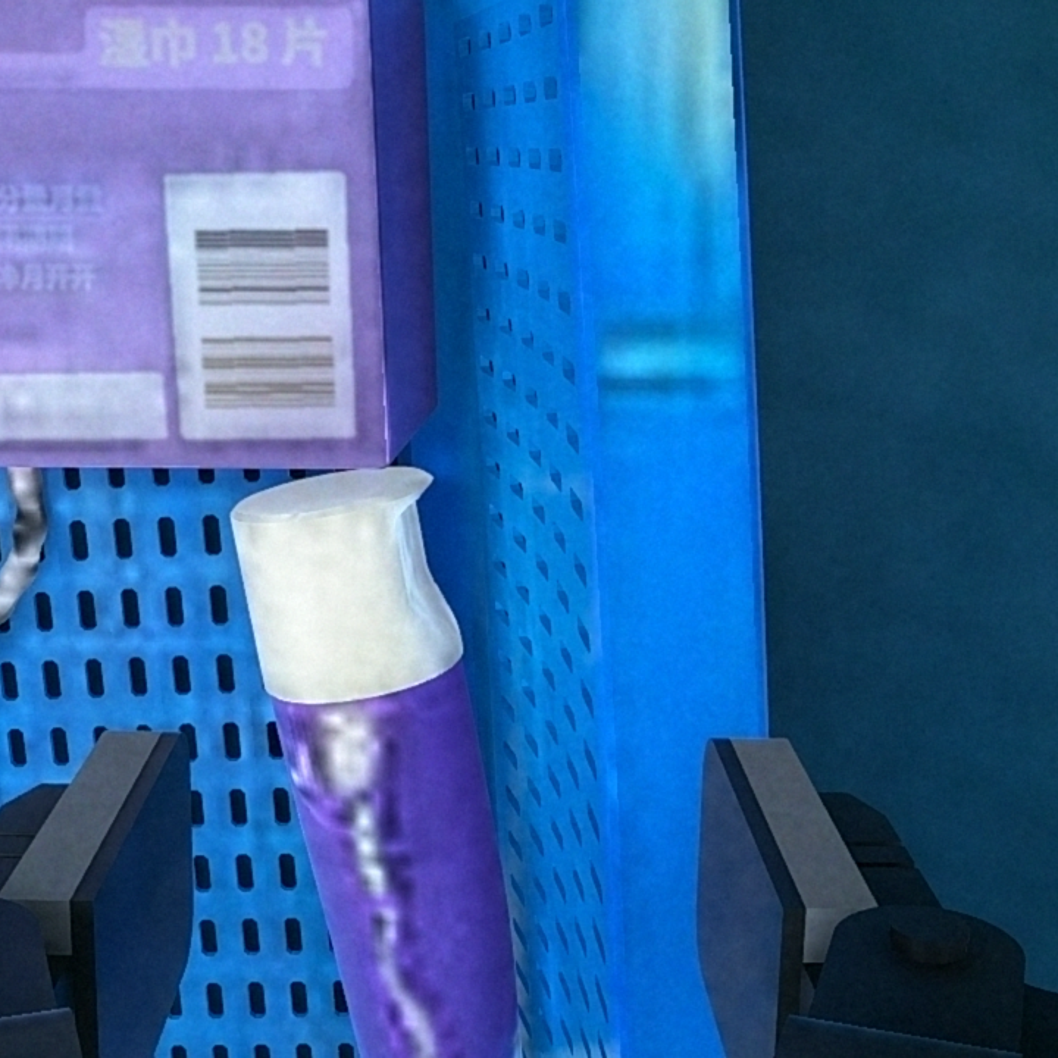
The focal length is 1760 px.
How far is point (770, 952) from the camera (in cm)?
12.4
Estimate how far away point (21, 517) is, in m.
0.289
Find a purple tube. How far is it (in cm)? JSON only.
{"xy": [432, 983], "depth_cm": 26.6}
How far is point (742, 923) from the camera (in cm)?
13.6
